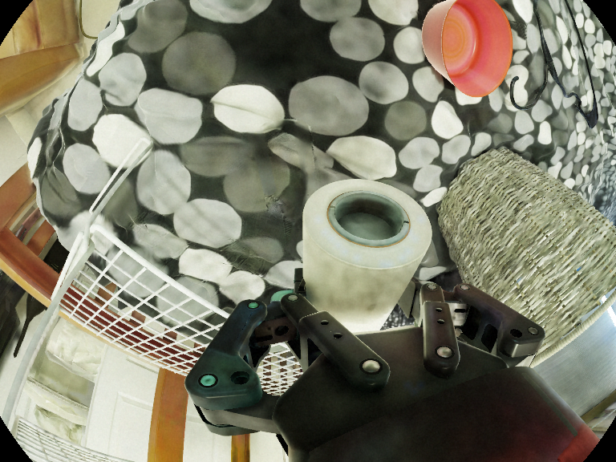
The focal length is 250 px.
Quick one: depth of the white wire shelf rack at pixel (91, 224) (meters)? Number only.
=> 0.154
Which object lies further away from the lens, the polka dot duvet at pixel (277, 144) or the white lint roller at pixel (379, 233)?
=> polka dot duvet
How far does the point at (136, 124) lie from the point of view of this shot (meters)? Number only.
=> 0.254
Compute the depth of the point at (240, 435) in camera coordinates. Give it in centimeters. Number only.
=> 57.7
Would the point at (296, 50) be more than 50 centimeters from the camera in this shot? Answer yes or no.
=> no
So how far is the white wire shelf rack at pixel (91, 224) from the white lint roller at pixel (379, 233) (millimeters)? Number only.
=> 223
